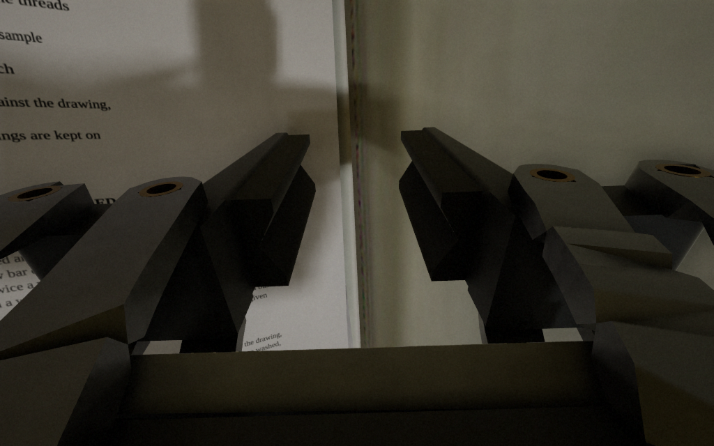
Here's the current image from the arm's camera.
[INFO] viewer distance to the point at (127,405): 2.1 centimetres
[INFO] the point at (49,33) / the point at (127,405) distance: 13.5 centimetres
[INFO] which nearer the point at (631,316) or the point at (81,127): The point at (631,316)
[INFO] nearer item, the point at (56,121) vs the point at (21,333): The point at (21,333)
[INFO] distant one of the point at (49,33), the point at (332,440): The point at (49,33)
